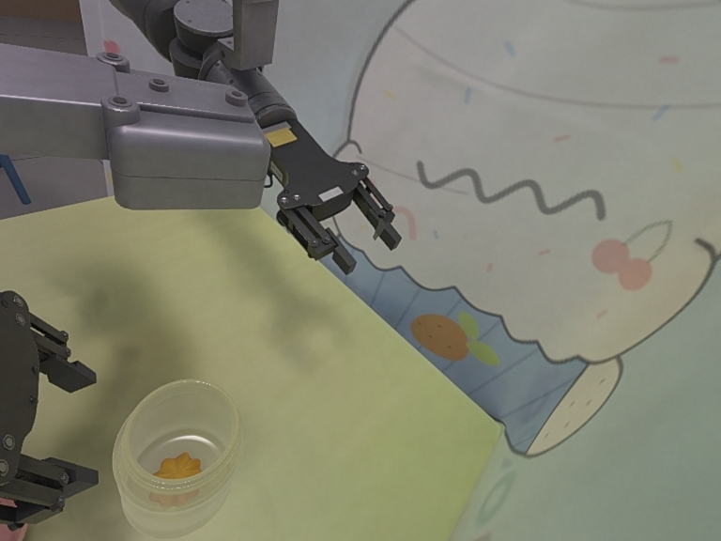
[request] Work out how far the clear jar near (196, 420) is from point (323, 152).
1) 52.1 centimeters
2) 26.4 centimeters
3) 103.1 centimeters
[reply] 2
[request] What distance separates the clear jar near (196, 420) from the camera?
1) 17.7 centimeters
2) 32.6 centimeters
3) 9.6 centimeters
[reply] 2
[request] Depth ordering question: point (277, 134) in front of point (7, 49) relative to the camera?
1) Yes
2) No
[reply] 2
[request] Figure out whether point (155, 206) or point (323, 152) is nearer the camera.
1) point (323, 152)
2) point (155, 206)
[reply] 2
[request] Point (173, 60) and point (23, 332): which one is nearer to the camera?
1) point (23, 332)
2) point (173, 60)
[reply] 1
[request] How far away from the viewer does point (179, 148) sit?
1) 43.6 centimeters
2) 9.8 centimeters
3) 4.7 centimeters
4) 20.7 centimeters
[reply] 2
